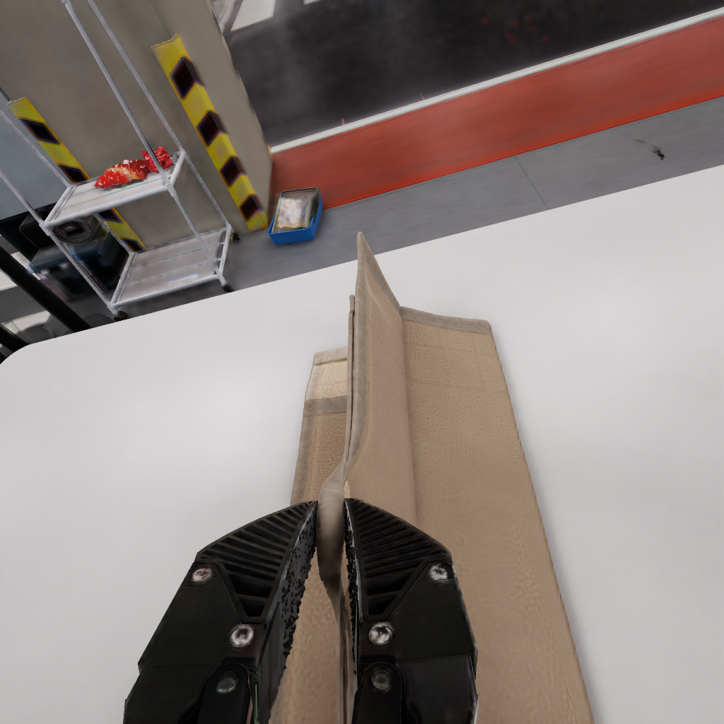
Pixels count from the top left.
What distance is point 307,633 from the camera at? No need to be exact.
0.25 m
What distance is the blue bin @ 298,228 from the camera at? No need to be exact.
1.93 m
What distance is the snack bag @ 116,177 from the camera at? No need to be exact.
1.63 m
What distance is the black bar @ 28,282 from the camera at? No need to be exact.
1.64 m
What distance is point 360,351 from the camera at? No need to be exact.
0.22 m
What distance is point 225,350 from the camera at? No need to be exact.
0.43 m
